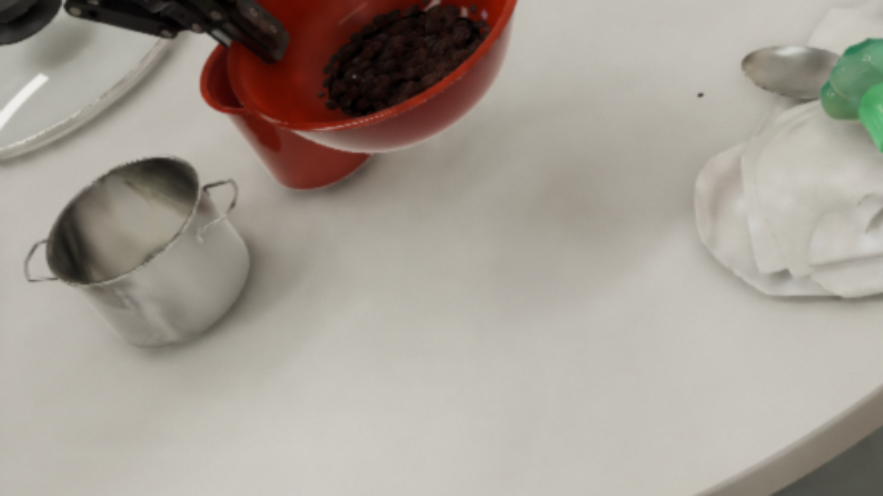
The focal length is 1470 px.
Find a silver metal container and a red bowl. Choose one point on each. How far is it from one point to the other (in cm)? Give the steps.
Silver metal container: pixel (192, 271), depth ≈ 82.1 cm
Red bowl: pixel (324, 11), depth ≈ 81.6 cm
Offset in the image plane ≈ 16.2 cm
Depth offset = 82.1 − 81.6 = 0.5 cm
Distance = √(offset in the image plane² + depth offset²) = √(16.2² + 0.5²) = 16.2 cm
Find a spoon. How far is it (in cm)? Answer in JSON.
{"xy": [788, 62], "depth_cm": 82.3}
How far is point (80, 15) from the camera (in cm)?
76.8
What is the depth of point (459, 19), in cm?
80.5
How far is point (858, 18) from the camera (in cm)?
83.3
